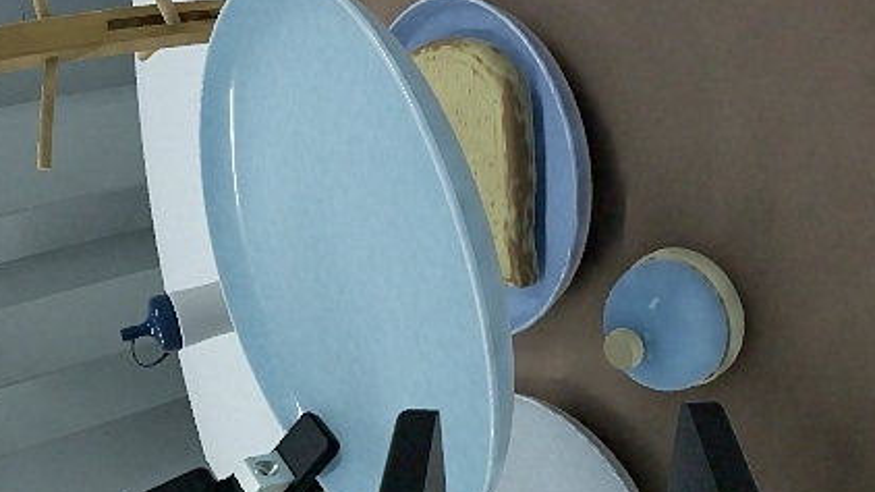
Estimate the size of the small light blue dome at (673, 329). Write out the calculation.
Actual size ≈ 6.3 cm
Edges: (673, 247), (673, 390)
Apparent size = 390 - 247 = 143 px
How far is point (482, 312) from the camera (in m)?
0.123
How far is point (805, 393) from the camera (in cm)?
25.4
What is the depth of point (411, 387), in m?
0.182
